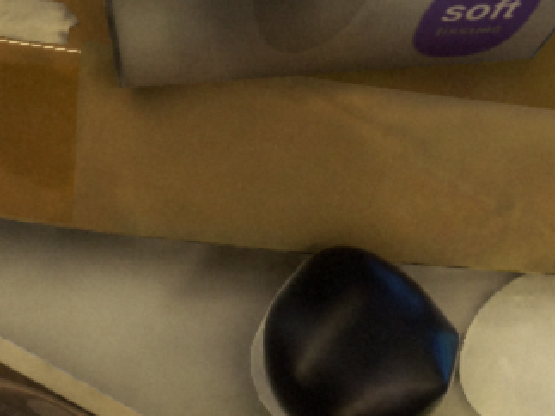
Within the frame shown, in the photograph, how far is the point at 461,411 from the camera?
0.192 meters

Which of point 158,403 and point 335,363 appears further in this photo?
point 158,403

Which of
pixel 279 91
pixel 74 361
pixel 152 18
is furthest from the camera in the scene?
pixel 74 361

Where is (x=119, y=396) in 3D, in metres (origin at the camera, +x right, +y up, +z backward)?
(-0.045, -0.054, -0.177)

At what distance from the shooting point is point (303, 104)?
0.158 metres

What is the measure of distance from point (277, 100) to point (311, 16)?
2.5 centimetres

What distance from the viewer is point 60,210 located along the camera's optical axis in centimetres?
16.1

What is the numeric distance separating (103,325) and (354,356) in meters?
0.081

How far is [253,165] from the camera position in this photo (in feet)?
0.529

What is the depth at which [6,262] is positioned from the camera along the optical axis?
18.4cm

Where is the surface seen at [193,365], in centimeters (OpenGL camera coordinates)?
(-2.5, -4.7, -18.3)

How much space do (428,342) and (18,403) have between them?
0.098 m

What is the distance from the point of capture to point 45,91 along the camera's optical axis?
0.153 metres

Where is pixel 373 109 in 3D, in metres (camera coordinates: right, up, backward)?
(0.025, 0.025, -0.160)

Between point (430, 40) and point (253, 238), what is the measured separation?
68mm

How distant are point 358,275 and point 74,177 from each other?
2.97 inches

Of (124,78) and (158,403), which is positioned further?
(158,403)

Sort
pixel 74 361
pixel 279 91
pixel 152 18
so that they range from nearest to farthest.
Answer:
pixel 152 18, pixel 279 91, pixel 74 361

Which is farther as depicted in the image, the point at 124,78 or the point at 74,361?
the point at 74,361

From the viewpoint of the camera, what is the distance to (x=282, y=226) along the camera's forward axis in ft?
0.547

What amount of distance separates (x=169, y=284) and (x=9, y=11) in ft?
0.278

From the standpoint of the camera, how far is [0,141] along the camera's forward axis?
155 mm

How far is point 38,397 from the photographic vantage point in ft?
0.507
